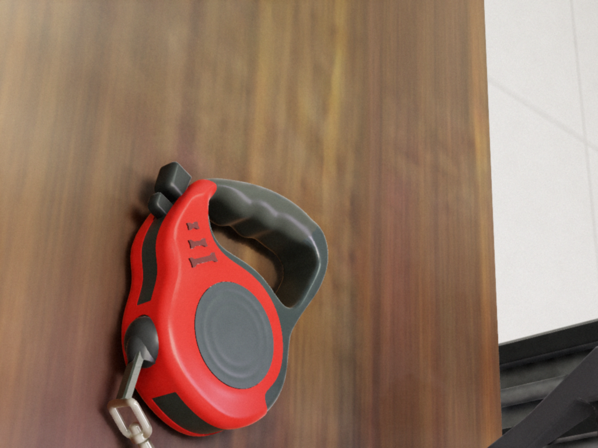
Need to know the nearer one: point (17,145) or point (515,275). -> point (17,145)
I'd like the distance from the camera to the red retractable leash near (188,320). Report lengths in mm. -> about 490 millimetres
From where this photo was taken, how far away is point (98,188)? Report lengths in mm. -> about 519 millimetres
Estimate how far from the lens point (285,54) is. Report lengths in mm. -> about 641 millimetres
